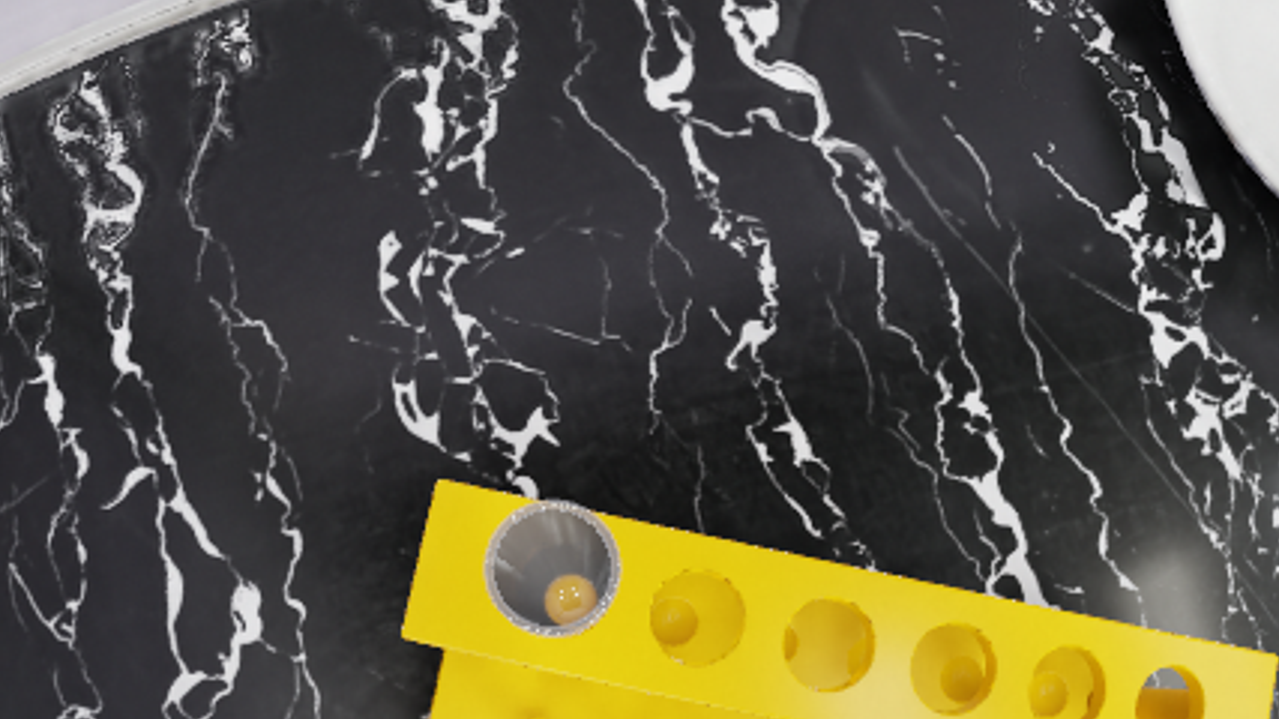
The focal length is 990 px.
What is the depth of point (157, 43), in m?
0.35
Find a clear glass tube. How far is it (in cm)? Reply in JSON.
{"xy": [552, 603], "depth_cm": 30.5}
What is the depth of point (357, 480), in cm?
32.6
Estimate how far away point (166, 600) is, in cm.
32.2
